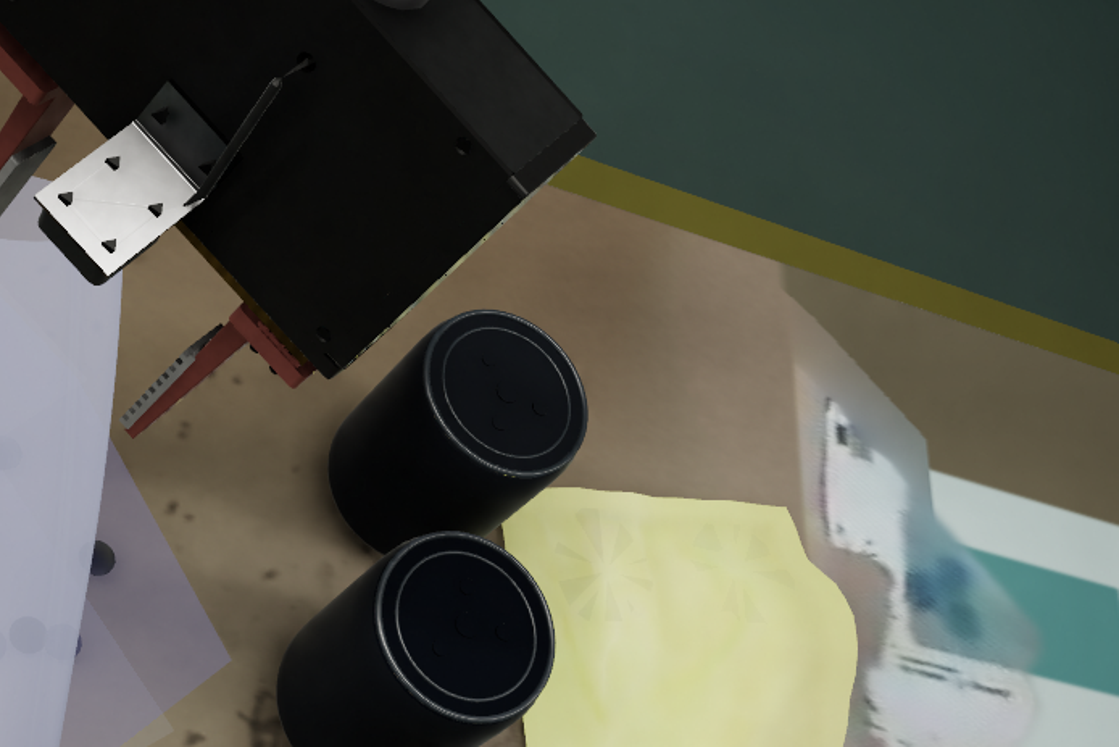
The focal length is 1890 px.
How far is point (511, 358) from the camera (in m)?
0.681
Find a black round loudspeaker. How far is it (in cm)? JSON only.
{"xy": [458, 641], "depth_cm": 61.5}
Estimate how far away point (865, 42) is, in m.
2.272
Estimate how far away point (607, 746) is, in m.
0.722
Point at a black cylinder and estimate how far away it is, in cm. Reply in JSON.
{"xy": [502, 420], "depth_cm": 66.4}
